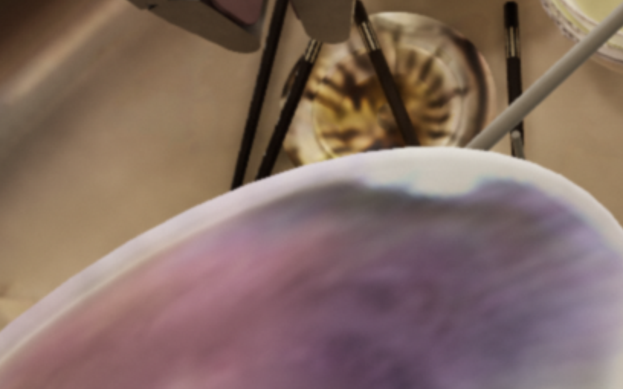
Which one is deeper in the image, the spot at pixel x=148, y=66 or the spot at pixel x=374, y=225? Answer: the spot at pixel x=148, y=66
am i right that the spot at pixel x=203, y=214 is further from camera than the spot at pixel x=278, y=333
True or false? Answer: false
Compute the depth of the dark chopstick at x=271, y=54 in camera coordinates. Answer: about 64.9 centimetres
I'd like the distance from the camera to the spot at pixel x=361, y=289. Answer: about 21.2 centimetres
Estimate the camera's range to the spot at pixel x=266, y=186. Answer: about 16.2 centimetres
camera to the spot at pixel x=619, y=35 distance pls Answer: about 53.3 centimetres
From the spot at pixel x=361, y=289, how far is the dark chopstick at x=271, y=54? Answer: about 44.9 centimetres
